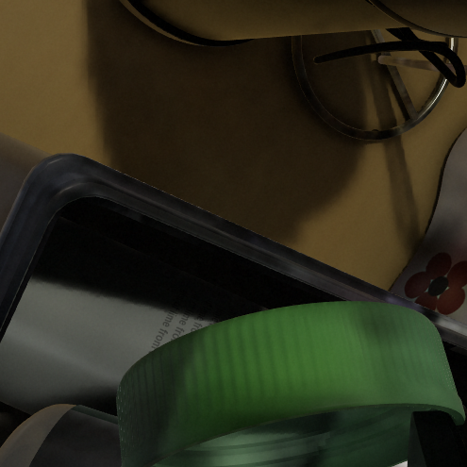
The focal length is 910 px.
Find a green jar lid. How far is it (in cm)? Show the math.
Location: (191, 413)
Endpoints: (118, 433), (449, 367)
Size in pixels = √((449 - 118)² + (433 - 367)²) = 338 px
Real size ≈ 5.5 cm
Depth = focal length · real size / size in pixels = 910 · 5.5 / 338 = 14.8 cm
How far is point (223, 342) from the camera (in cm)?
13.7
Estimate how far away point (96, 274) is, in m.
0.256
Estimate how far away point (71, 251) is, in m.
0.259
